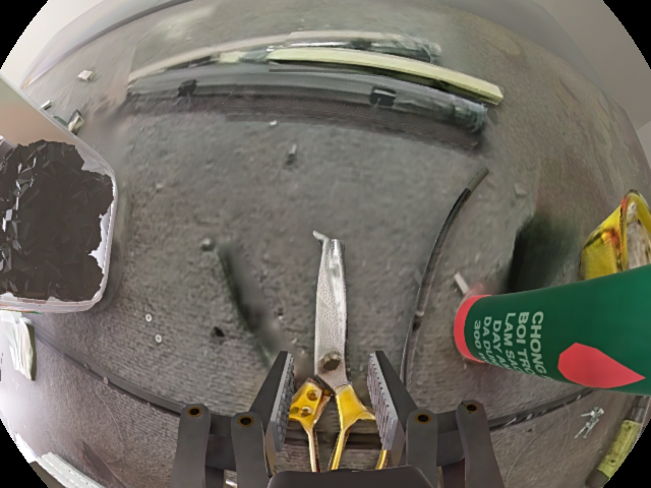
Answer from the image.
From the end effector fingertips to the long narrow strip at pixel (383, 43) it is thirty-one centimetres.
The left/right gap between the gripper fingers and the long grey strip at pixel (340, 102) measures one centimetre right.
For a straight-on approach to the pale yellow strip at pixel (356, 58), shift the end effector three centimetres right and twenty-five centimetres up.
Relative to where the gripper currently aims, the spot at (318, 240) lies one centimetre left and seven centimetres up.
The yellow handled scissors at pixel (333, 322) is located four centimetres from the end effector's fingertips.
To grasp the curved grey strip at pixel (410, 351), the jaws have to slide right.
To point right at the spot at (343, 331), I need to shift one centimetre right and one centimetre up.
